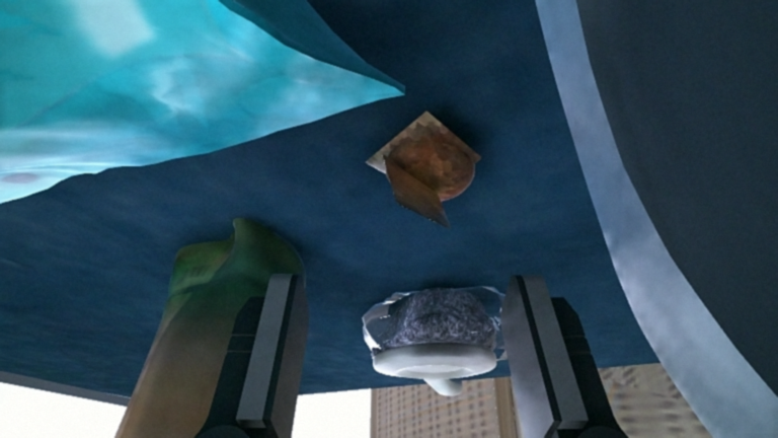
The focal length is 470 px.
remaining stroke from the fingertips to the point at (x=259, y=124): 6 mm
the point at (x=94, y=223) lateral side vs the fingertips: left
Euclidean distance to the brown wrapper from fingertips: 39 mm
the point at (x=94, y=223) approach depth from the fingertips: 73 mm
